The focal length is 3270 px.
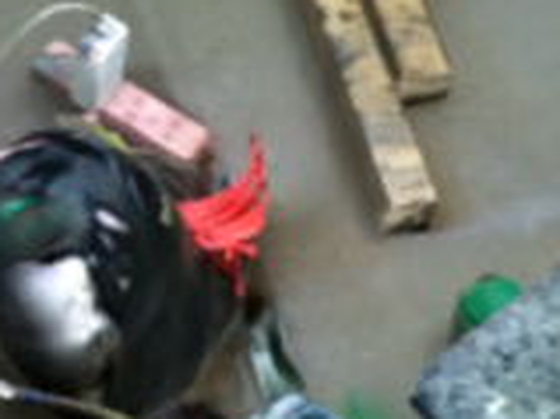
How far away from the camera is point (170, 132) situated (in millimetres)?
2429

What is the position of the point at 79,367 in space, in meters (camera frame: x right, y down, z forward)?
(-0.132, 0.104, 2.158)

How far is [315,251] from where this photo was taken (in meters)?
2.399

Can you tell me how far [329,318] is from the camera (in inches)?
92.99

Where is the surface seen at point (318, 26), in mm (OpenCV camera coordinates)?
(30, -140, 2500)

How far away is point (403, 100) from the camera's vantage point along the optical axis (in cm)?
248.4

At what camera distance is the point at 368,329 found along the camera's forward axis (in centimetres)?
236.1

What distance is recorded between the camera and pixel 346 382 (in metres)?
2.328

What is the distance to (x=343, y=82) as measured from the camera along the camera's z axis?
2.459 meters

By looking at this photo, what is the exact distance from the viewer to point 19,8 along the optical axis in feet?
8.225
